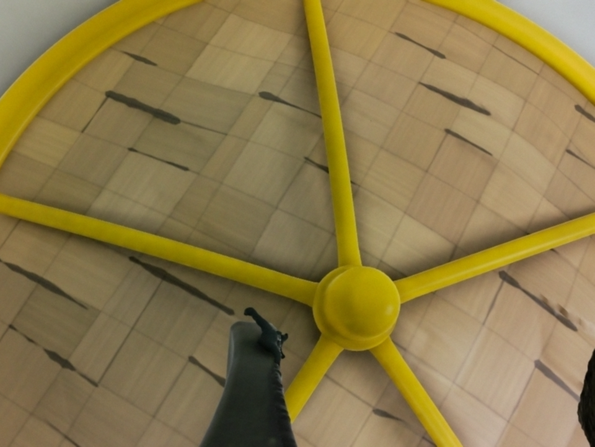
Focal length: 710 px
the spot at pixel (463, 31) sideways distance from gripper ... right 1.6 inches
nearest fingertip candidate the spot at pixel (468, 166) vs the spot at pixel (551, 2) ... the spot at pixel (468, 166)
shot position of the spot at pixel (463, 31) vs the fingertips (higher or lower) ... higher
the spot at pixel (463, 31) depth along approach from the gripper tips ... 4.2 inches
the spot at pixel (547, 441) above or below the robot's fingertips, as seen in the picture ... below
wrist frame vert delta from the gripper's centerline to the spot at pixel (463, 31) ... up 1.5 inches
